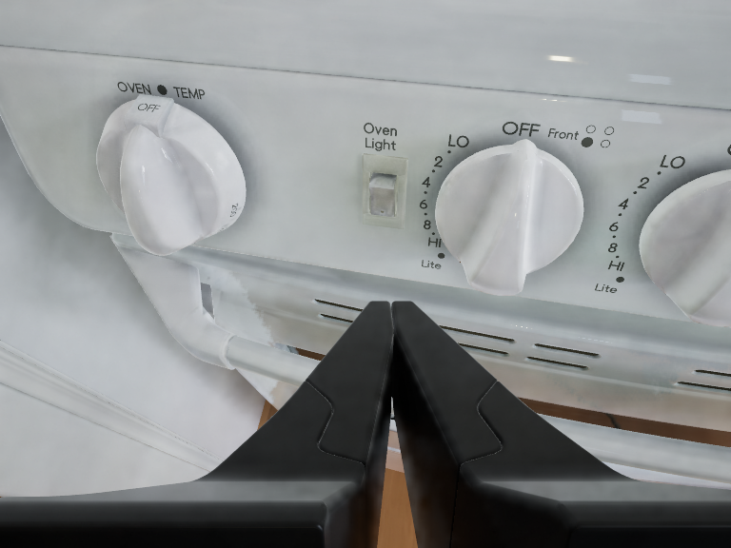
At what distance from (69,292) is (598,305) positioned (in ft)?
1.29

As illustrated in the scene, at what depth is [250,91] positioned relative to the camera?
194mm

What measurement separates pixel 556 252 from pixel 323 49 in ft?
0.35

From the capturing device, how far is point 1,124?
34.1cm

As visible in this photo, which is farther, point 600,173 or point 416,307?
point 600,173

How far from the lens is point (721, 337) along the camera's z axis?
25.1 centimetres

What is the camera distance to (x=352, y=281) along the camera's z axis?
0.28 metres

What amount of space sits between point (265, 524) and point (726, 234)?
0.597 feet

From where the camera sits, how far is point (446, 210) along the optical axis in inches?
7.48

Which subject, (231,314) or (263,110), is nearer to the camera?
(263,110)

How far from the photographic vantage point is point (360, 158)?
202 mm

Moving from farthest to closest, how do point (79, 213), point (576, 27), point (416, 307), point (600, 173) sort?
1. point (79, 213)
2. point (600, 173)
3. point (576, 27)
4. point (416, 307)

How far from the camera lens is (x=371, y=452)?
0.06m

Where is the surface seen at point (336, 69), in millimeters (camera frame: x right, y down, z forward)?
(-10, -69, 182)

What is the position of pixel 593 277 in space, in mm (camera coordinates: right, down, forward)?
(91, 1, 214)

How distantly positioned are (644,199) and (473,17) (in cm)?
8.7

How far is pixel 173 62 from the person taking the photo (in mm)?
194
